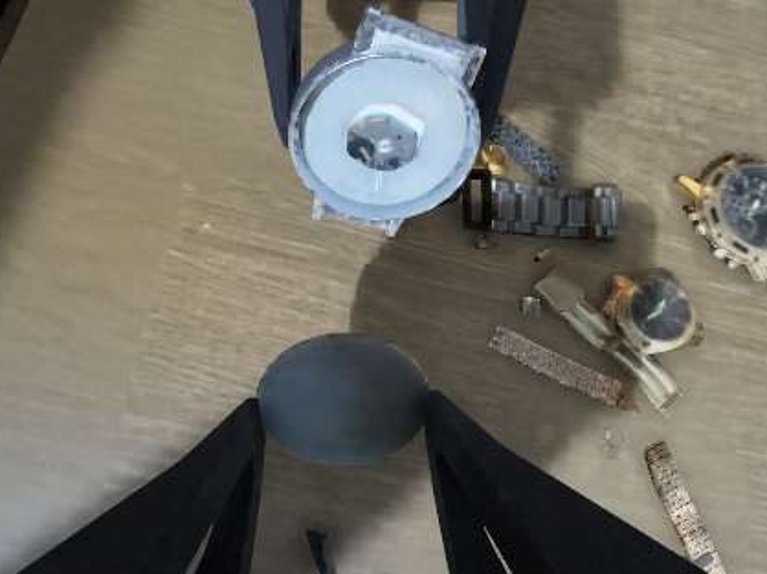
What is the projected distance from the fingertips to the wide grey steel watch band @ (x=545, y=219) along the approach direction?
0.091 metres more.
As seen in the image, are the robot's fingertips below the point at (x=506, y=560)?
No.
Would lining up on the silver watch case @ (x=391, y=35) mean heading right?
Yes.
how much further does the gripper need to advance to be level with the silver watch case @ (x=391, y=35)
0.019 metres or so.
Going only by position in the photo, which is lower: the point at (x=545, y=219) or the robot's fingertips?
The robot's fingertips are lower in the photo.
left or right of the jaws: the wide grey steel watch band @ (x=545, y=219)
My answer: right.
